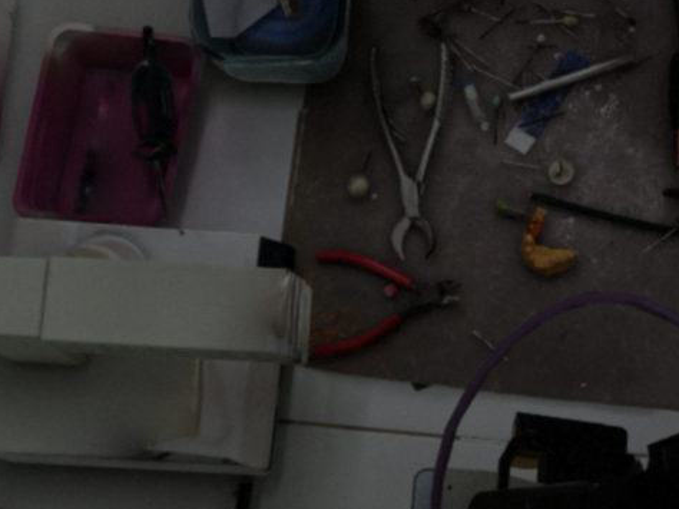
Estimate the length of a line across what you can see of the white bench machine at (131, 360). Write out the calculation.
Real size: about 19.6 cm
Edge pixels: (125, 467), (140, 226)
Size in pixels = sqrt((140 - 125)^2 + (467 - 226)^2) = 241 px
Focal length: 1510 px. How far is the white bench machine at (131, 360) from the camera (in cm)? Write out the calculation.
Distance = focal length * real size / size in pixels = 1510 * 19.6 / 241 = 122.8 cm
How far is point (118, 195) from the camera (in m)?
1.31
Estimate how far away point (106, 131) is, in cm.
131.7
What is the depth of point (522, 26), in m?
1.34
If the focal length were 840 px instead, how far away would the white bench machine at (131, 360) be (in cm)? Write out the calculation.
Distance = focal length * real size / size in pixels = 840 * 19.6 / 241 = 68.3 cm
